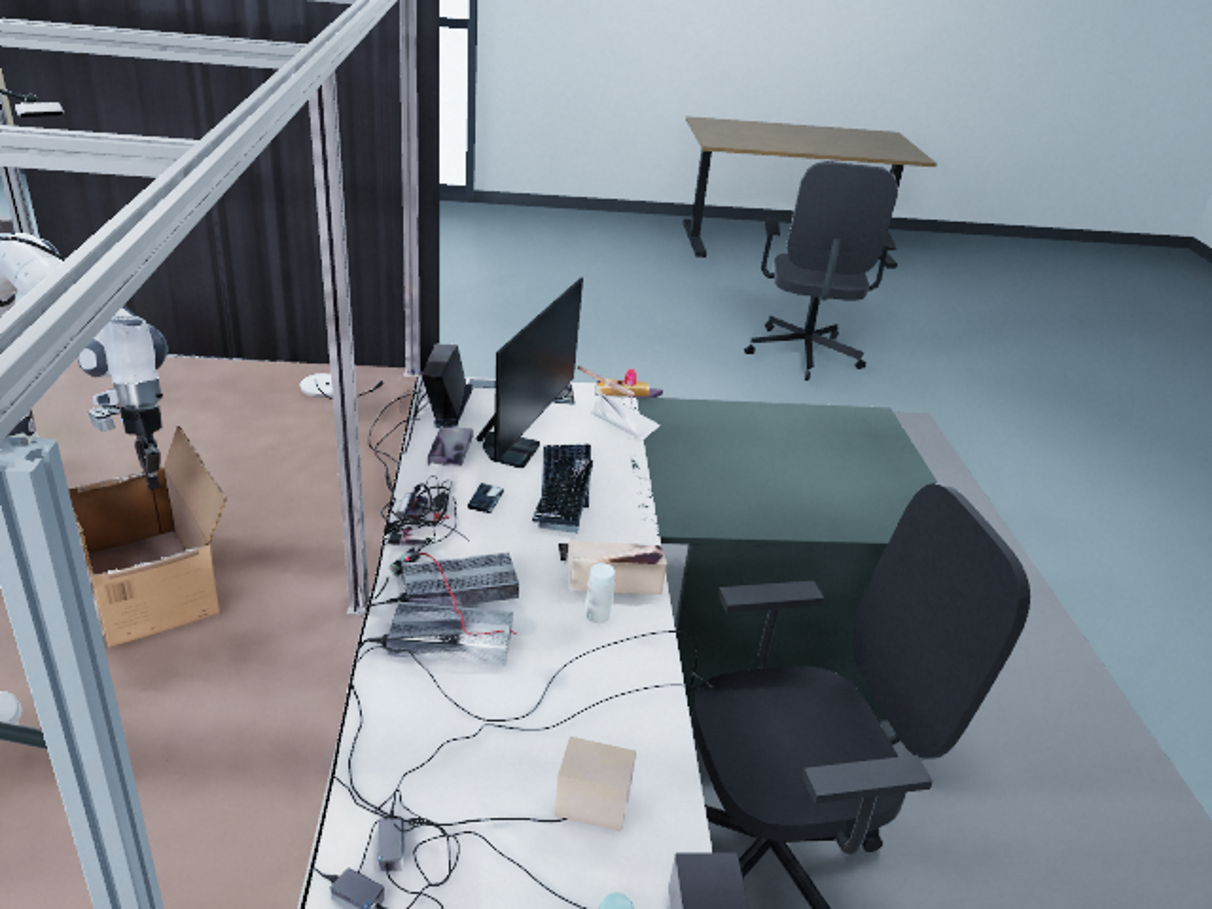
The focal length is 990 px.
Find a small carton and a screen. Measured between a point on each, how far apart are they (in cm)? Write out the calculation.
Small carton: at (584, 766), depth ≈ 181.4 cm
Screen: at (540, 364), depth ≈ 274.0 cm
Gap across the image ≈ 83.4 cm
Depth gap = 274.0 - 181.4 = 92.6 cm
Straight-line distance = √(gap across the image² + depth gap²) = √(83.4² + 92.6²) = 124.6 cm
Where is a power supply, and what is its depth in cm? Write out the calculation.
Location: (423, 586)
Edges: (403, 587), (516, 575)
Apparent span = √((516 - 403)² + (587 - 575)²) = 114 px
Physical span ≈ 26.7 cm
Distance from the camera = focal length · physical span / apparent span = 990 · 26.7 / 114 = 231.9 cm
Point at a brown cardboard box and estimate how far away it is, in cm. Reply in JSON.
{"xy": [133, 608], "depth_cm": 209.2}
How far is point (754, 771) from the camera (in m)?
2.30
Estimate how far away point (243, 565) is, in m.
2.38
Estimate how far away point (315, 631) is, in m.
2.21
